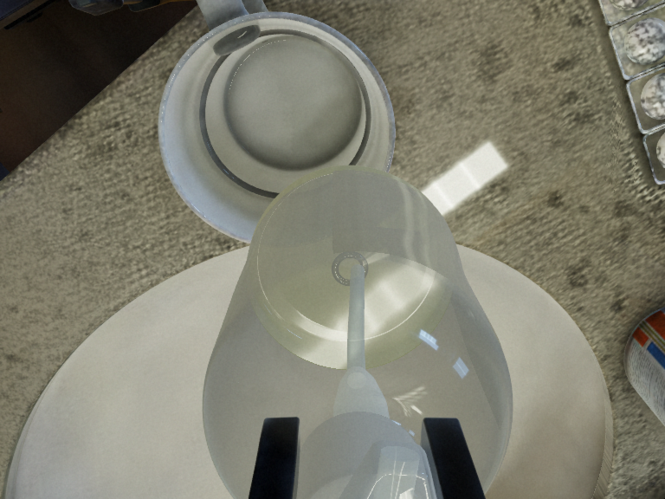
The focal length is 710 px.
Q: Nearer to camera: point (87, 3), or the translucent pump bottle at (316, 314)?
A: The translucent pump bottle at (316, 314) is nearer.
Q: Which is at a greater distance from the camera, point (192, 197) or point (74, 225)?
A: The more distant is point (74, 225).
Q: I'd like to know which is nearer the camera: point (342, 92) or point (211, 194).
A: Going with point (211, 194).
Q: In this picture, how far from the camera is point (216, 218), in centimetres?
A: 28.9 centimetres.
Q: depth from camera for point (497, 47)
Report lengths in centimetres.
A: 36.5 centimetres or so.
